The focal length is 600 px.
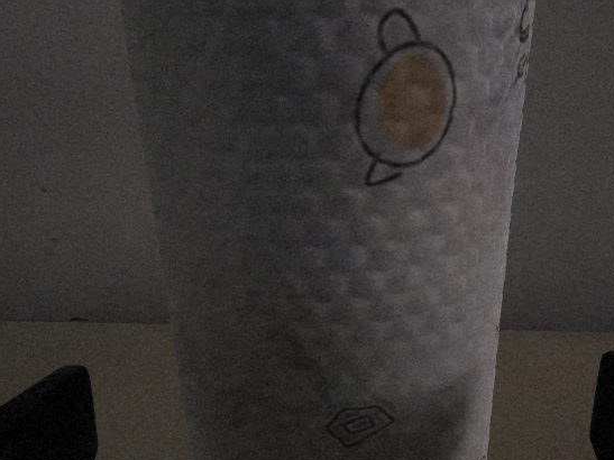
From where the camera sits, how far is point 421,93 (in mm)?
94

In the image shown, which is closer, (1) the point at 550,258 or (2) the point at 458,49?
(2) the point at 458,49

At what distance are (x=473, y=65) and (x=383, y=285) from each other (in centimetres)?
4.0

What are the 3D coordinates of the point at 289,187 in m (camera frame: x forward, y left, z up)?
(0.100, 0.003, 0.007)

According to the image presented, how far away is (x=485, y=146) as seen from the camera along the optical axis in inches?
4.16

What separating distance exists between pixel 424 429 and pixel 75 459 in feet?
0.227

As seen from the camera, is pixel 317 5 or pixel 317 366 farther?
pixel 317 366

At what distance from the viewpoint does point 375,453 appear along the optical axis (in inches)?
4.92

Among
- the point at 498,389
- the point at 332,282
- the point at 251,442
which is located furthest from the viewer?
the point at 498,389

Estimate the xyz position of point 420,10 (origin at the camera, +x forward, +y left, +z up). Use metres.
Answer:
(0.089, -0.017, 0.033)

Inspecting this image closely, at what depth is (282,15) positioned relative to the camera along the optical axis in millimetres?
87

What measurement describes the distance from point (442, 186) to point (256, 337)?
0.045 metres

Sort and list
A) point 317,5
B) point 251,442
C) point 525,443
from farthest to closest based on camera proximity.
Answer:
point 525,443, point 251,442, point 317,5

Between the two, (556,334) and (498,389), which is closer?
(498,389)

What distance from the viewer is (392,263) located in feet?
0.348

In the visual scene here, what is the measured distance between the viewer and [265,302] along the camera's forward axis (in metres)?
0.111

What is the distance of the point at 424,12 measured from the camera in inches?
3.51

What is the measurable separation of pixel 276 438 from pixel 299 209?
52mm

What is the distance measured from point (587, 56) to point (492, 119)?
0.269 meters

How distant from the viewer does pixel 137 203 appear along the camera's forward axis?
1.309 ft

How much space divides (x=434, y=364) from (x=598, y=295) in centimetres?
32.1

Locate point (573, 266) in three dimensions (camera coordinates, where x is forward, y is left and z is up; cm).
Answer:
(38.6, -17.2, -2.4)

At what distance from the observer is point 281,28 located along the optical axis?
0.290 feet
